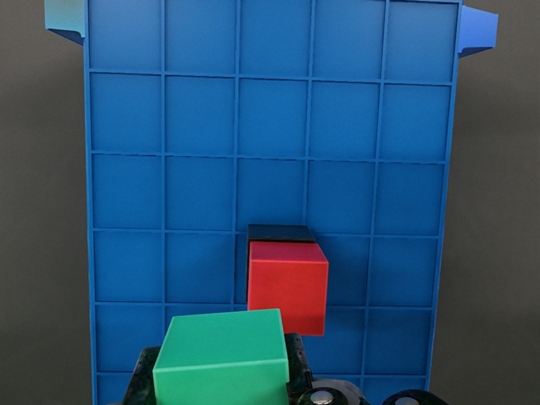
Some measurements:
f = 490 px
### Estimate the distance between the camera and the black cube near (x=295, y=231). Measure in cm. Just the number.
27

### Looking at this photo, is pixel (x=85, y=57) or pixel (x=517, y=390) farther from where the picture was taken?
pixel (x=517, y=390)

### i need the depth for pixel (x=5, y=250)
Measure in cm. Just the number.
44

### What is the Euclidean distance between pixel (x=85, y=57) and the black cube near (x=295, y=231)? Measure in cm. Just the number.
15

### distance camera pixel (x=399, y=282)
Measure in cm. Just the number.
30

